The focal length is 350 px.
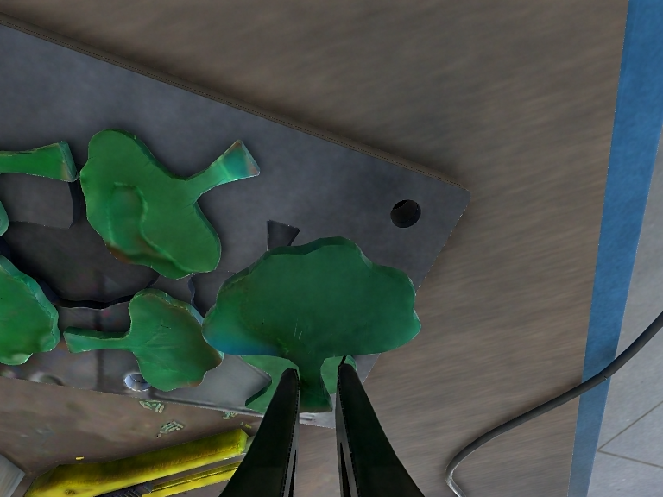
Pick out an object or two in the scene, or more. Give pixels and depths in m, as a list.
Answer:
- dark grey cord [573, 392]: 0.204 m

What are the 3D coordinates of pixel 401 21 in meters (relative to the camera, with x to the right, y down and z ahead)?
(0.022, -0.072, 0.110)

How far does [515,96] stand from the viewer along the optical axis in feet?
0.407

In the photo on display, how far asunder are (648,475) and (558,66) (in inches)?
18.88

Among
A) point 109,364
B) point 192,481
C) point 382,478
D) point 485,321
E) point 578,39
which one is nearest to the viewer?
point 382,478

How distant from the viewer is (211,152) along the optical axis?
0.109 metres

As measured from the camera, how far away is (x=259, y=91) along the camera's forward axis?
11.7 cm

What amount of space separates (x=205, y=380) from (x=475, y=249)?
0.448ft

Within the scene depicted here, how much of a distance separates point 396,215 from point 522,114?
2.29 inches

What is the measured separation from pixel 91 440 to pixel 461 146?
254mm

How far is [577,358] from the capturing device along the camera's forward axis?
0.197 meters

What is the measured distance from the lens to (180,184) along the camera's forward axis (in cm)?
10.8

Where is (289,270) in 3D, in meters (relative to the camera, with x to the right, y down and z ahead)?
(-0.009, 0.005, 0.075)

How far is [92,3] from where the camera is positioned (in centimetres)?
10.2

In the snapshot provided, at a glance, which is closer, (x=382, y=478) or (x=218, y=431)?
(x=382, y=478)

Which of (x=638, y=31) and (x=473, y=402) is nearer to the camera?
(x=638, y=31)

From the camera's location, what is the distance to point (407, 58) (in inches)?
4.55

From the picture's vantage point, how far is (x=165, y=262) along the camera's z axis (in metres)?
0.122
